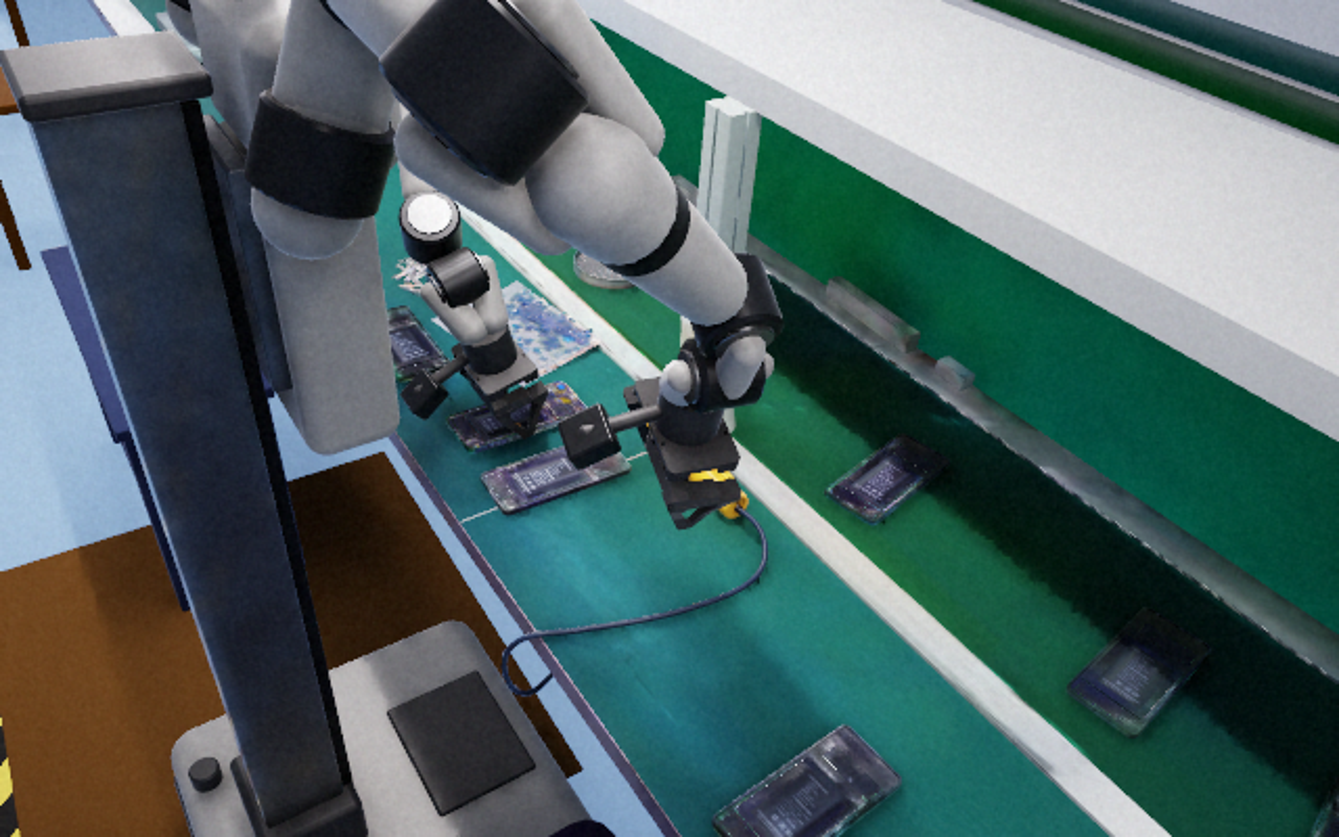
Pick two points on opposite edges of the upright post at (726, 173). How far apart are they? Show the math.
Real size ≈ 5.6 cm
Opposite edges: (701, 172), (755, 176)
Size in pixels = sqrt((755 - 701)^2 + (176 - 172)^2) = 54 px
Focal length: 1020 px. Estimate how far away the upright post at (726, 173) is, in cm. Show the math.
Distance = focal length * real size / size in pixels = 1020 * 5.6 / 54 = 105.8 cm
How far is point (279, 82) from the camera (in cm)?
69.6
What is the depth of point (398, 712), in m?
1.521
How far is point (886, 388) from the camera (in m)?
1.332
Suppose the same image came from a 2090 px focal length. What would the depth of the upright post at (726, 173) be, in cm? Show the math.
Distance = focal length * real size / size in pixels = 2090 * 5.6 / 54 = 216.7 cm
